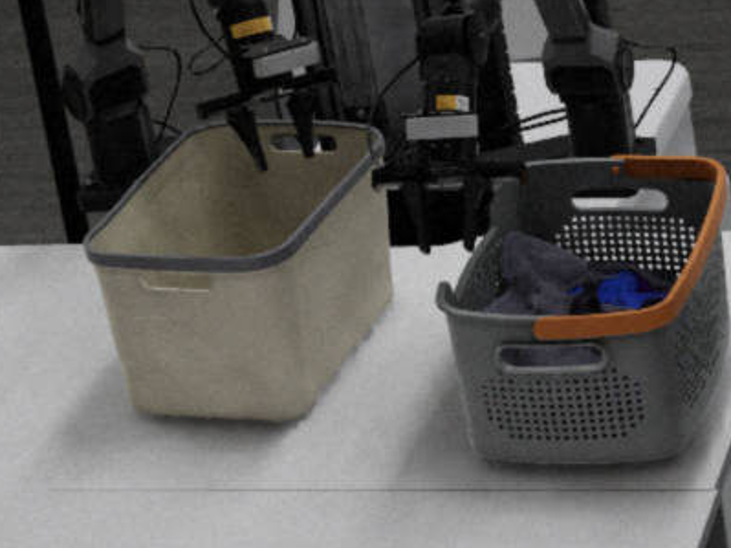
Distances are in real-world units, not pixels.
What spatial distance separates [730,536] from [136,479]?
0.680 m

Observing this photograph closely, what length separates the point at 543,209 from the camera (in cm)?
456.1

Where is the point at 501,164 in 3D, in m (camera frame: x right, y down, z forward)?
(0.143, -0.116, 4.290)

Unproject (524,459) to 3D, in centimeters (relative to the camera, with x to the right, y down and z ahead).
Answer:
(17.0, 19.7, 431.6)

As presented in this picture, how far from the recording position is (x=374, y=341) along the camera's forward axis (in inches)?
182.74

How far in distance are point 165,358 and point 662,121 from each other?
114.7cm

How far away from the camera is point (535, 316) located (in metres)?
4.215

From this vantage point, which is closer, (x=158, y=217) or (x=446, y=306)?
(x=446, y=306)

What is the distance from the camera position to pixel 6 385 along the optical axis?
184.40 inches

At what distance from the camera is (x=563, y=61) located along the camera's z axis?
4.783 metres

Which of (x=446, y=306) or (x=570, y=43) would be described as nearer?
(x=446, y=306)

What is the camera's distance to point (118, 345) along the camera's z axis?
14.856 ft

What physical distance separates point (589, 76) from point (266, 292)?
59.0cm

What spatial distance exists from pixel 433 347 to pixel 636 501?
458 mm

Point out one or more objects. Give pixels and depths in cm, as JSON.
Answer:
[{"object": "beige box", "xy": [277, 255], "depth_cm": 440.0}, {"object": "grey plastic basket", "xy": [698, 187], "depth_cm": 449.1}]

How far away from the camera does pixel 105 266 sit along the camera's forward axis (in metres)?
4.460

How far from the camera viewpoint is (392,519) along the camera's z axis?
4.272 m

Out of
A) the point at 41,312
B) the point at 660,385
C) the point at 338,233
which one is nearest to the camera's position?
the point at 660,385
